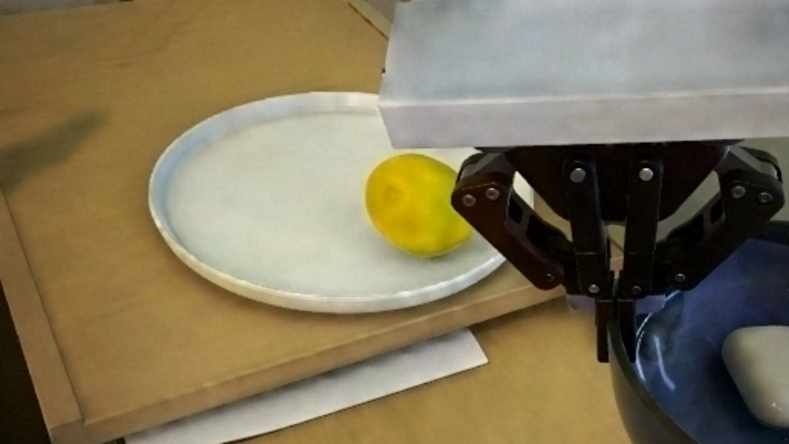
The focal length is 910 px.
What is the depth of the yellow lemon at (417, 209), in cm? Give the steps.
Physical span ≈ 6.7 cm
Endpoints: (402, 154), (430, 256)
Span in the image = √((430 - 402)² + (256 - 154)²) = 106 px
Distance = focal length × physical span / span in the image = 910 × 6.7 / 106 = 57.5 cm
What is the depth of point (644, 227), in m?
0.347
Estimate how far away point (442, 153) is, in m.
0.705
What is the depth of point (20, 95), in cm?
72.8
